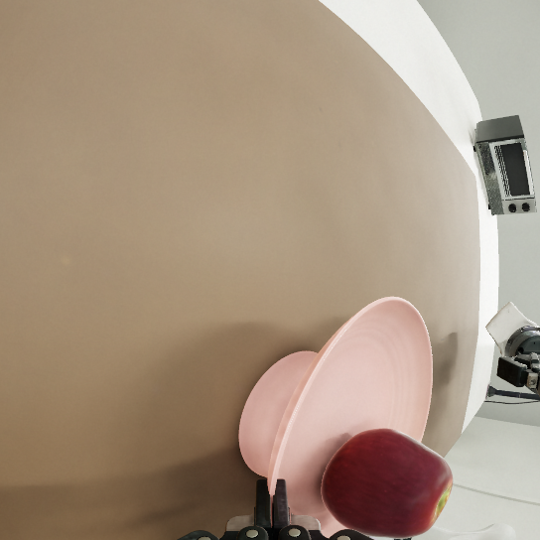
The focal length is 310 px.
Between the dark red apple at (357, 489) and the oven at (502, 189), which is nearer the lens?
The dark red apple.
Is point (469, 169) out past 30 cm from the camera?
Yes.
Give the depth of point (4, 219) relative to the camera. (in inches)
4.6 in.
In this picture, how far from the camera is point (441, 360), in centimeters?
50.4 cm.
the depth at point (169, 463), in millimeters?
171 mm.
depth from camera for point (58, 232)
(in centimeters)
13.6 cm.
